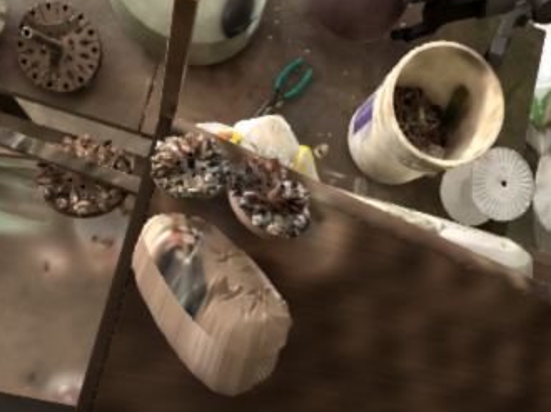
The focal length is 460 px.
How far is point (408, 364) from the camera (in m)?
0.705
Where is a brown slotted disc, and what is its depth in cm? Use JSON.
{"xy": [62, 44], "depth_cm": 73.8}
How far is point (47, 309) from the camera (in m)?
0.865
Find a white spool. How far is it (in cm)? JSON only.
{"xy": [508, 179], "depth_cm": 85.1}
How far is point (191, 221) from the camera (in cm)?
60.2
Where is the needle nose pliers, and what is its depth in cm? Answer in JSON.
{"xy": [296, 90], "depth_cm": 85.6}
